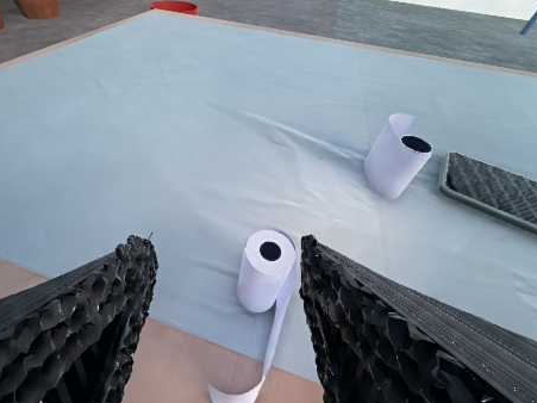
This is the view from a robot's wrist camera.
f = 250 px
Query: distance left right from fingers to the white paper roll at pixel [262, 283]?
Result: From here, 1.7cm to the right.
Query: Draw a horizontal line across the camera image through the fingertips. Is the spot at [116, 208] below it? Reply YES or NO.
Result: NO.
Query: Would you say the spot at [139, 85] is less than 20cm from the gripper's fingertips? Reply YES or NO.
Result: NO.
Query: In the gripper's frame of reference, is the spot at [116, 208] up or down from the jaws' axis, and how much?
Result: The gripper's vertical error to the spot at [116, 208], expressed in its own frame, is 4.8cm down.
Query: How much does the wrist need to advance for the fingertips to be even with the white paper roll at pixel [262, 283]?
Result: 3.4cm forward.
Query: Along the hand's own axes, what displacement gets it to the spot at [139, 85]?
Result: The TCP reaches the spot at [139, 85] after a tool-frame translation of 13.9cm to the left, 4.3cm up and 32.8cm forward.
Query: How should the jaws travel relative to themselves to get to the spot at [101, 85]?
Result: To get to the spot at [101, 85]: 19.1cm to the left, 4.4cm up and 31.9cm forward.
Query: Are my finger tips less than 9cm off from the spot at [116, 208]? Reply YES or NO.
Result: NO.
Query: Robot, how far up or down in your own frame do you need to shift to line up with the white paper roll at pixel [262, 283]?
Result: Offset is 4.5cm down.
